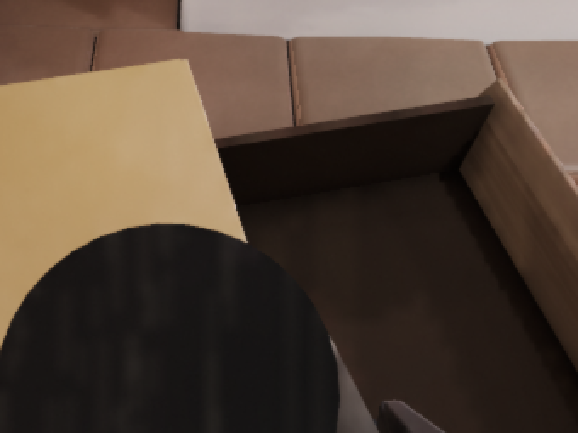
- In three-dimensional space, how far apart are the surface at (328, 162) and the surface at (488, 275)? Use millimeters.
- 163 mm
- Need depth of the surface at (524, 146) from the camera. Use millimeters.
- 610 mm
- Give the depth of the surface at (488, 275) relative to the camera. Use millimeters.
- 632 mm
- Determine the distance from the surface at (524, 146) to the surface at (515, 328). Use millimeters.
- 147 mm
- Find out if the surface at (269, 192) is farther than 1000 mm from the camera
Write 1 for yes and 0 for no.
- 0
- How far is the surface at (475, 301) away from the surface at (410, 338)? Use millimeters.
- 68 mm
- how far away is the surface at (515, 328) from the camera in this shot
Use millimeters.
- 607 mm
